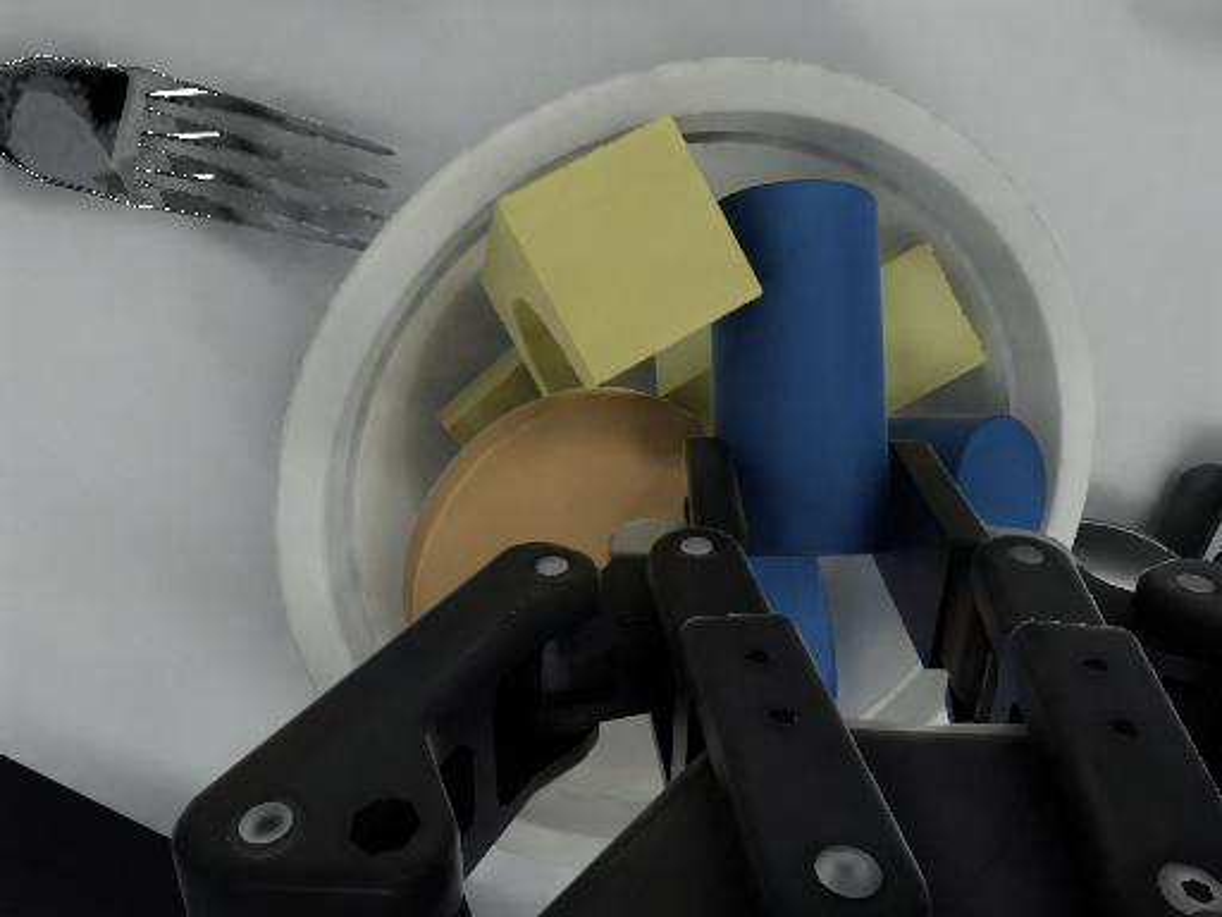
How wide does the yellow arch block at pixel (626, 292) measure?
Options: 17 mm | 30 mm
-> 30 mm
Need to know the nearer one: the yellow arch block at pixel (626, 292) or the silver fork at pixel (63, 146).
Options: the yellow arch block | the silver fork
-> the yellow arch block
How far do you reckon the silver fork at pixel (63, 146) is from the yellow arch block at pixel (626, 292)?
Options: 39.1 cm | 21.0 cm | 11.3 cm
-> 11.3 cm
